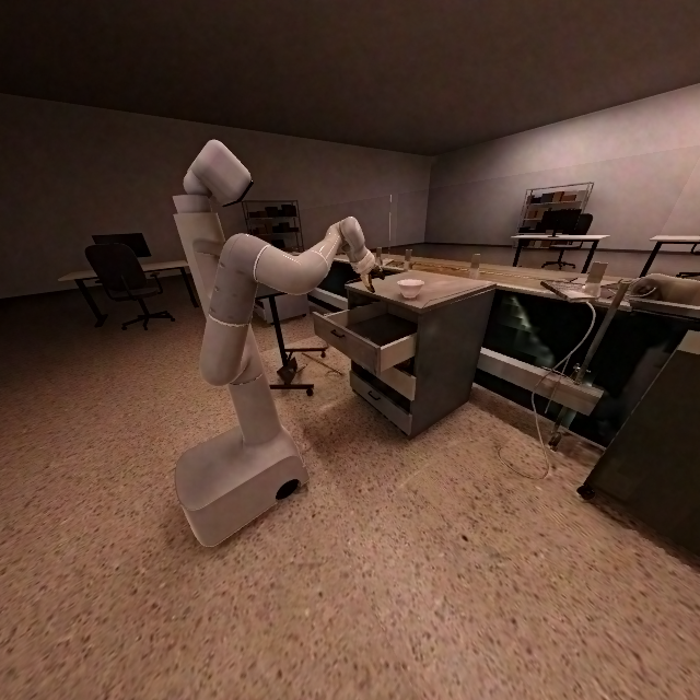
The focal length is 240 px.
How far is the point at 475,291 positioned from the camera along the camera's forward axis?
3.933ft

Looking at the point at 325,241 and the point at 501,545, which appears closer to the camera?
the point at 325,241

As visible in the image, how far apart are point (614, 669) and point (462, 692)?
46.1 cm

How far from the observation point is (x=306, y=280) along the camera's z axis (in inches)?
23.95

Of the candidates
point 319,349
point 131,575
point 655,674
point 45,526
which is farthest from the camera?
point 319,349

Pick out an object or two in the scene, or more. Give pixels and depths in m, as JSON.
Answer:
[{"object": "rolling table", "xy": [291, 366], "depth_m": 2.092}, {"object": "drawer cabinet", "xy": [383, 340], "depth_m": 1.281}]

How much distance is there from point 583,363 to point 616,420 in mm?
314

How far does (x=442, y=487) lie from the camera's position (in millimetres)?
1198

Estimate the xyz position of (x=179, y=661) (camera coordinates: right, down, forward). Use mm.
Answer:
(-540, 988, 753)

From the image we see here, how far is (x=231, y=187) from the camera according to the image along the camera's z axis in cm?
65.3

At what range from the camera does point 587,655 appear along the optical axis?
72.5cm

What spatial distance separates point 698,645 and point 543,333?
3.749 feet

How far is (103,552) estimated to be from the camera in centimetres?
102.0

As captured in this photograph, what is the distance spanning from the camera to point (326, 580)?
2.977 feet

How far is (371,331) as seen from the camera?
138.9cm

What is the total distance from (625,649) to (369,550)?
0.814m

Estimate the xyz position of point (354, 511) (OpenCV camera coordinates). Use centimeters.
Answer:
(2.3, 76.0, 111.8)

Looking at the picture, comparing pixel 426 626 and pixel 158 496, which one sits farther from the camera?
pixel 158 496
